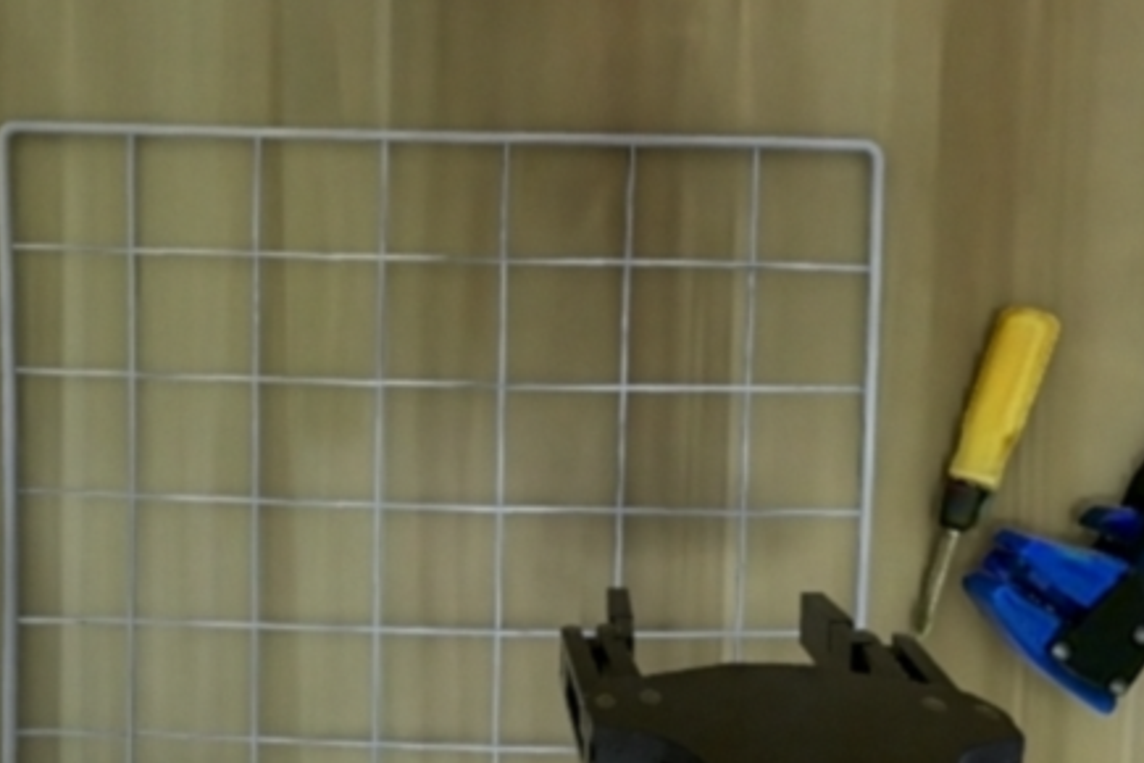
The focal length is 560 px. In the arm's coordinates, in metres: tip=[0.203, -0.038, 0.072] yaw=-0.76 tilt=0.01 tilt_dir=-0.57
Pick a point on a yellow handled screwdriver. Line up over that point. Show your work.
Yellow handled screwdriver: pixel (1003, 424)
Spot straight below the gripper: (687, 568)
Gap right in the image ≈ 0.114 m
Gap up in the image ≈ 0.063 m
Image right, in the arm's axes = (cos(yaw), sin(yaw)) = (cos(-0.76), sin(-0.76)) = (0.725, -0.689)
Image up, in the arm's axes = (-sin(yaw), cos(yaw)) = (0.689, 0.725)
Move = gap right * image right + gap up * image up = 0.114 * (0.725, -0.689) + 0.063 * (0.689, 0.725) = (0.126, -0.033) m
Goal = tip + move = (0.203, -0.038) + (0.126, -0.033) = (0.329, -0.071) m
Length of the move = sqrt(0.126^2 + (-0.033)^2) = 0.130 m
Lined up already (within 0.02 m)? 0.130 >= 0.02, so no
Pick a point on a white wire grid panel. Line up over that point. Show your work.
White wire grid panel: pixel (3, 172)
Spot straight below the gripper: (687, 568)
Gap right in the image ≈ -0.272 m
Gap up in the image ≈ 0.154 m
Image right, in the arm's axes = (cos(yaw), sin(yaw)) = (cos(-0.76), sin(-0.76)) = (0.725, -0.689)
Image up, in the arm's axes = (-sin(yaw), cos(yaw)) = (0.689, 0.725)
Move = gap right * image right + gap up * image up = -0.272 * (0.725, -0.689) + 0.154 * (0.689, 0.725) = (-0.091, 0.299) m
Goal = tip + move = (0.203, -0.038) + (-0.091, 0.299) = (0.112, 0.261) m
Length of the move = sqrt((-0.091)^2 + 0.299^2) = 0.313 m
Lined up already (within 0.02 m)? 0.313 >= 0.02, so no
